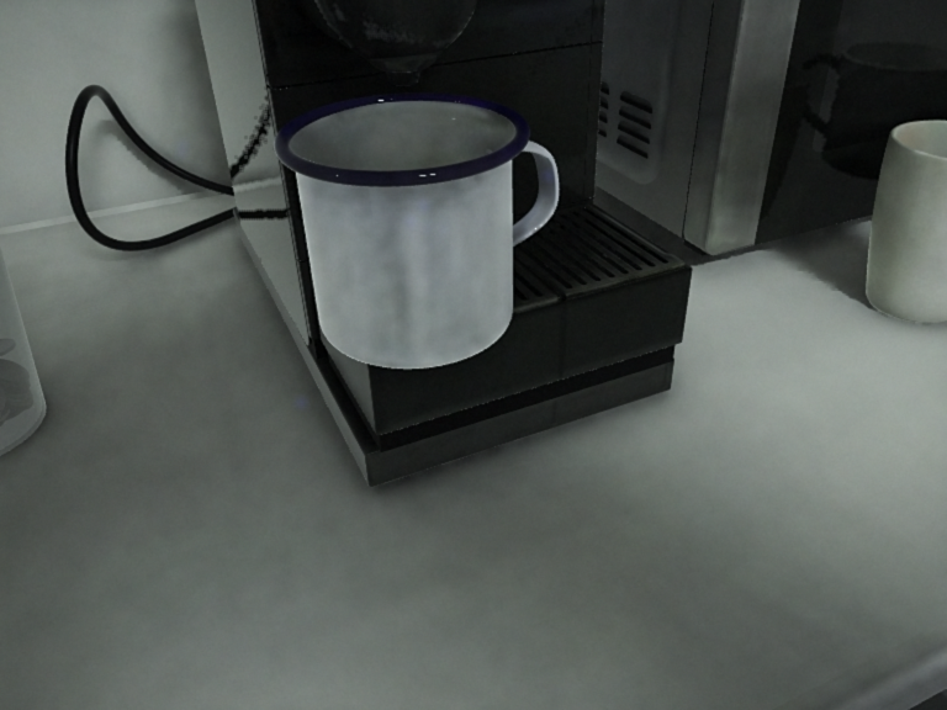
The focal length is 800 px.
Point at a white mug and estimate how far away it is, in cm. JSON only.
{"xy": [406, 300], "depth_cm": 28.5}
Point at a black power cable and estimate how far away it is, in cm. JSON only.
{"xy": [89, 227], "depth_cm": 51.9}
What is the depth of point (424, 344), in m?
0.30
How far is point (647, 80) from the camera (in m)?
0.51
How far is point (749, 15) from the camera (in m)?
0.43
